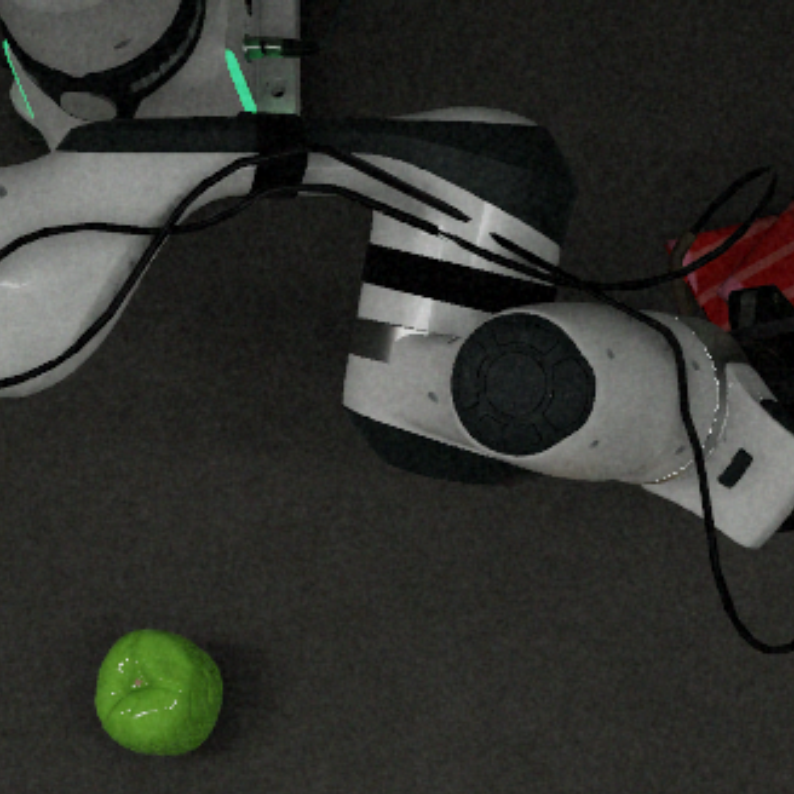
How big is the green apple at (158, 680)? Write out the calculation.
True size ≈ 7.3 cm
Edges: (158, 629), (158, 754)
Size in the image = 754 - 629 = 125 px
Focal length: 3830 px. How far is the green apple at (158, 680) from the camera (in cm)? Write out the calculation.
Distance from the camera = focal length · true size / size in the image = 3830 · 7.3 / 125 = 223.7 cm
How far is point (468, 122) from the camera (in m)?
1.897
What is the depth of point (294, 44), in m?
2.367
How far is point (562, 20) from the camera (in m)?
2.412
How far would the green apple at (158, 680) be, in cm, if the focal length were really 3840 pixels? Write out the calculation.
Distance from the camera = focal length · true size / size in the image = 3840 · 7.3 / 125 = 224.3 cm
